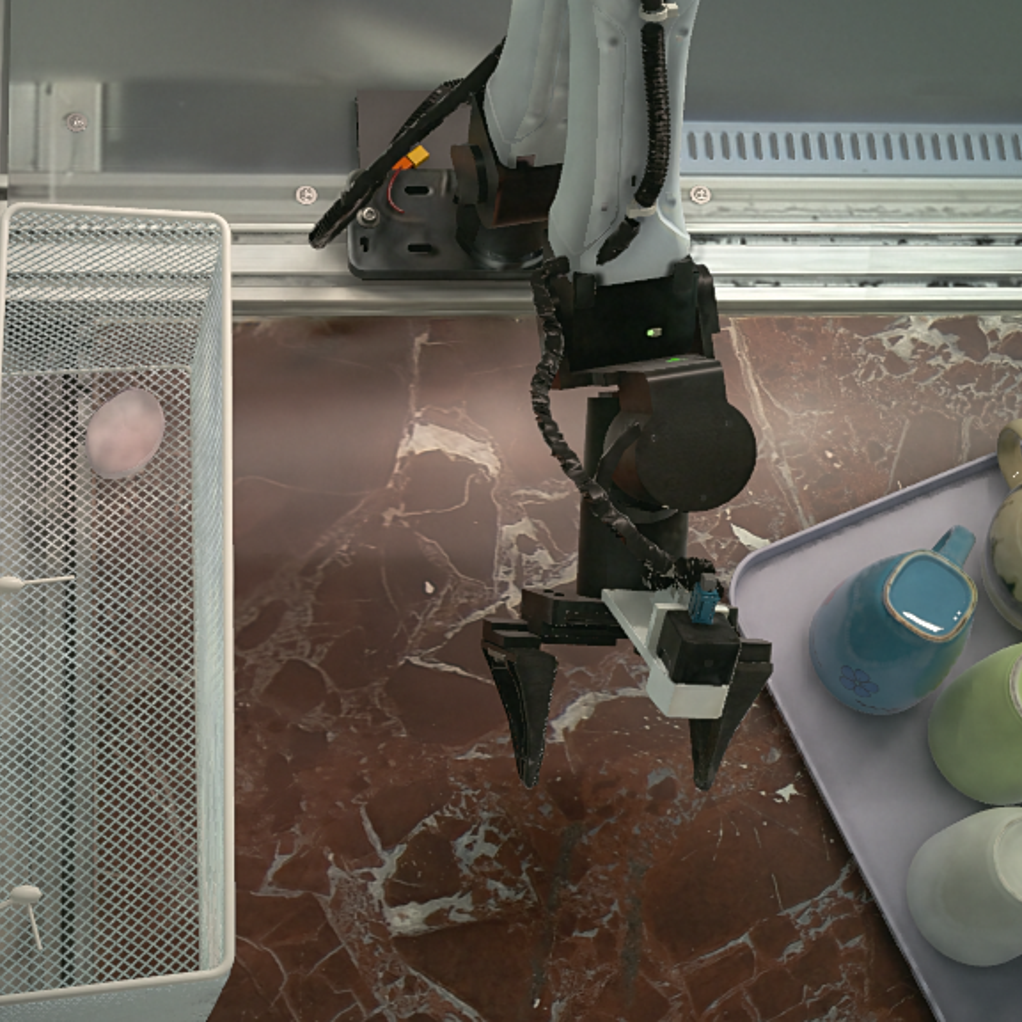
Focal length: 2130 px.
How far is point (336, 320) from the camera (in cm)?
133.6
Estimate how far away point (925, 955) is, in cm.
122.5
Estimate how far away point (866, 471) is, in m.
1.331
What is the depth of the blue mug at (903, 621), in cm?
127.8
